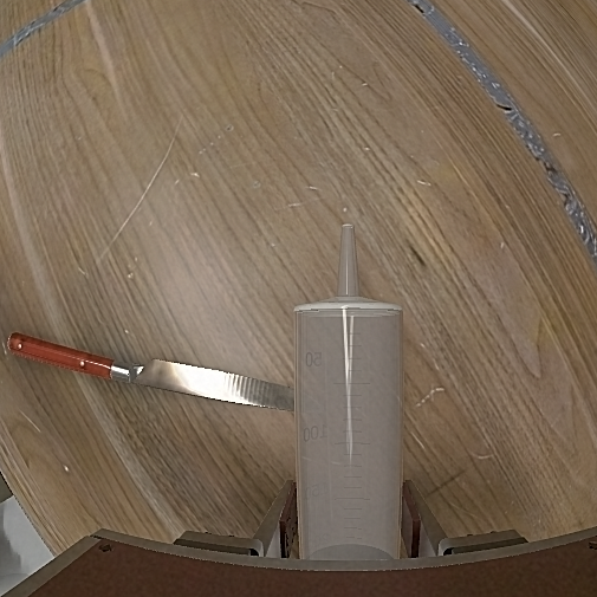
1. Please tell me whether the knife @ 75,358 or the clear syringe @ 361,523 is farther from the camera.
The knife
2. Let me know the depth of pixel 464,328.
224 millimeters
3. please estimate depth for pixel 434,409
219 millimeters
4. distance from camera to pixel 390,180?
232 millimeters
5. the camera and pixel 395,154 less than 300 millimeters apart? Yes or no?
Yes
